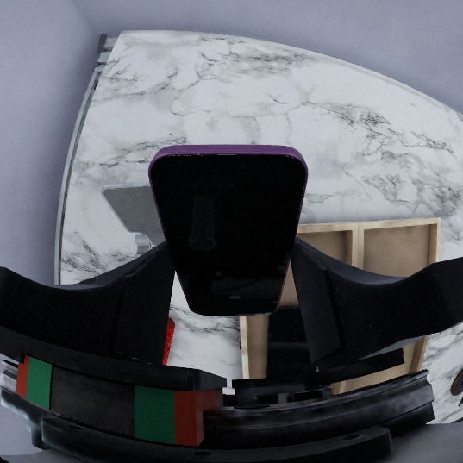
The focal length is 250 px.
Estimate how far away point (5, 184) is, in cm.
19.4
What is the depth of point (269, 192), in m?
0.111
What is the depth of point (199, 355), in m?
0.290
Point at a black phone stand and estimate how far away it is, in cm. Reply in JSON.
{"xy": [462, 381], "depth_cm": 32.3}
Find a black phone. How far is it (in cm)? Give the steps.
Pixel: (215, 236)
Opposite edges: (162, 229), (297, 229)
Apparent span = 297 − 162 = 135 px
Physical span ≈ 7.0 cm
Depth = focal length × physical span / apparent span = 250 × 7.0 / 135 = 13.0 cm
